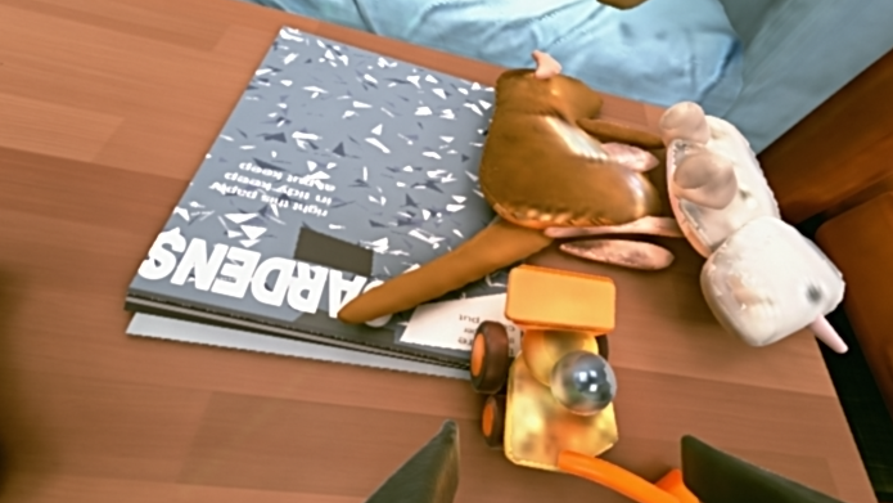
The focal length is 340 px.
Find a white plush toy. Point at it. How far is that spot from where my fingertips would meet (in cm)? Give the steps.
Where the fingertips would meet: pixel (569, 456), depth ≈ 13.2 cm
White plush toy: pixel (771, 273), depth ≈ 21.7 cm
Forward = object depth − fingertip depth = 21.7 − 13.2 = 8.5 cm
Right of the fingertips ≈ 15.6 cm
Down from the fingertips ≈ -7.2 cm
Total distance = √(forward² + right² + down²) = √(8.5² + 15.6² + (-7.2)²) = 19.2 cm
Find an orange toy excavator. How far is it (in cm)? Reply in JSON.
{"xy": [574, 378], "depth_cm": 14.9}
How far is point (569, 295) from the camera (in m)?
0.161
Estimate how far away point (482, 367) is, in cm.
18.1
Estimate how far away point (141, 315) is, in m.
0.191
